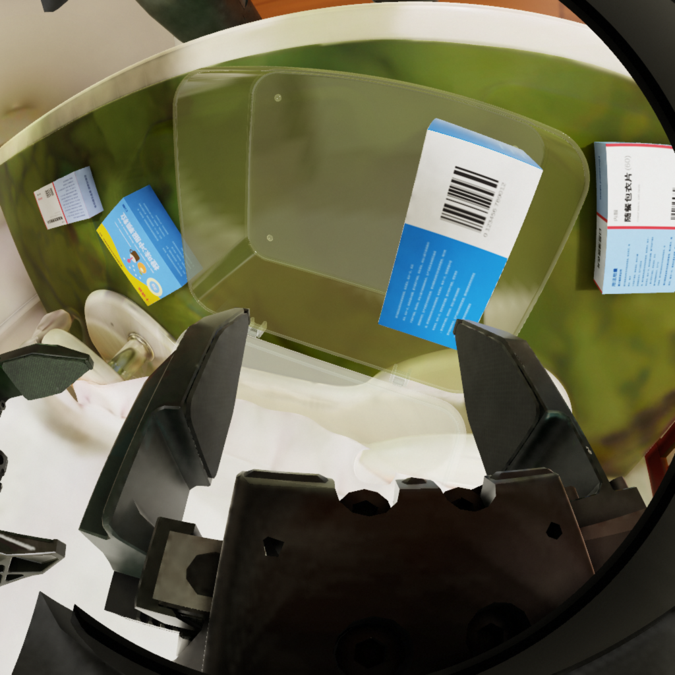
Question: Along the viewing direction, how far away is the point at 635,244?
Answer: About 173 millimeters from the camera.

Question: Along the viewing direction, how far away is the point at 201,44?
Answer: About 197 millimeters from the camera.

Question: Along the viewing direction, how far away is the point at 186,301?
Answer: About 391 millimeters from the camera.

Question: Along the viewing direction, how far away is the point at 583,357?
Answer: About 267 millimeters from the camera.

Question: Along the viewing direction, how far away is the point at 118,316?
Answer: About 445 millimeters from the camera.

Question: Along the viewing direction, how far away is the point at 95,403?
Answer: About 370 millimeters from the camera.

